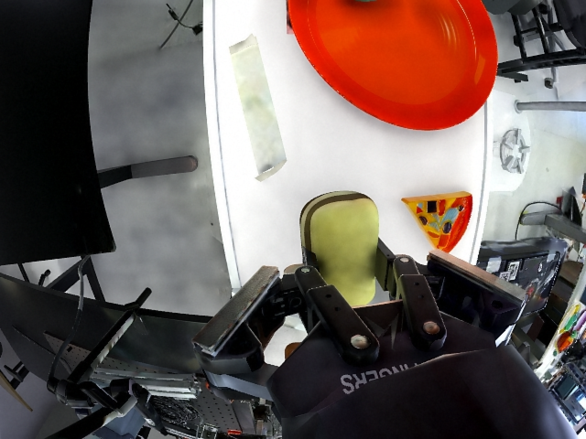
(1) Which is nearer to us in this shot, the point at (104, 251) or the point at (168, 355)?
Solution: The point at (104, 251).
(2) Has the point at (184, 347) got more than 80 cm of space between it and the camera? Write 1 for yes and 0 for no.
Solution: 0
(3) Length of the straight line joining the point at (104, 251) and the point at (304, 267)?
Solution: 41.2 cm.
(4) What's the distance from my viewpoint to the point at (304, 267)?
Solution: 12.5 cm.
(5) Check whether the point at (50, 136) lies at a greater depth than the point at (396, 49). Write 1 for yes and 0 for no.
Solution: 1
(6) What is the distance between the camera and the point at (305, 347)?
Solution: 7.7 cm.
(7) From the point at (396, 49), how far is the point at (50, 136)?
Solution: 53.4 cm.
